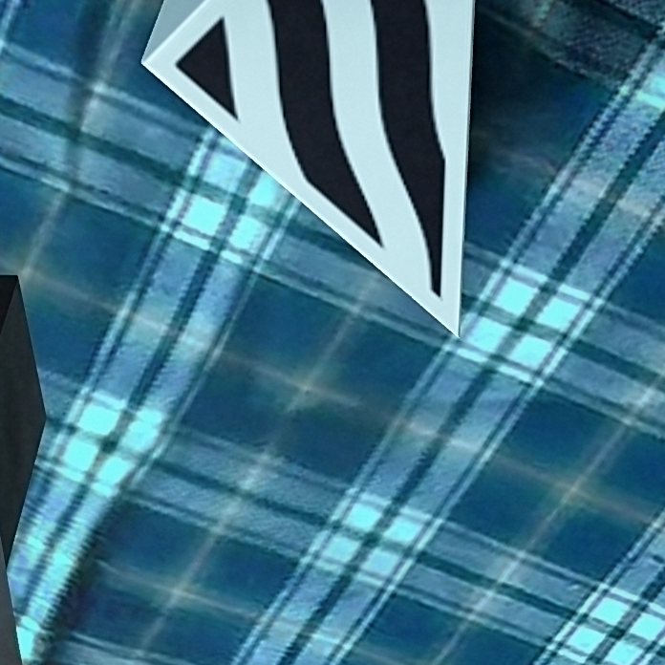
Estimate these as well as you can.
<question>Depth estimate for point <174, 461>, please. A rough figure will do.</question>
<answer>Around 7 in</answer>
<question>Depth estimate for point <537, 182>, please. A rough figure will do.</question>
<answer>Around 6 in</answer>
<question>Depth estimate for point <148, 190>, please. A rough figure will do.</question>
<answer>Around 6 in</answer>
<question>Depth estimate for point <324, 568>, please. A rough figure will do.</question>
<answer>Around 7 in</answer>
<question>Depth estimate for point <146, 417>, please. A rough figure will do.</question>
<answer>Around 7 in</answer>
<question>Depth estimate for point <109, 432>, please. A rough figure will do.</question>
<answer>Around 7 in</answer>
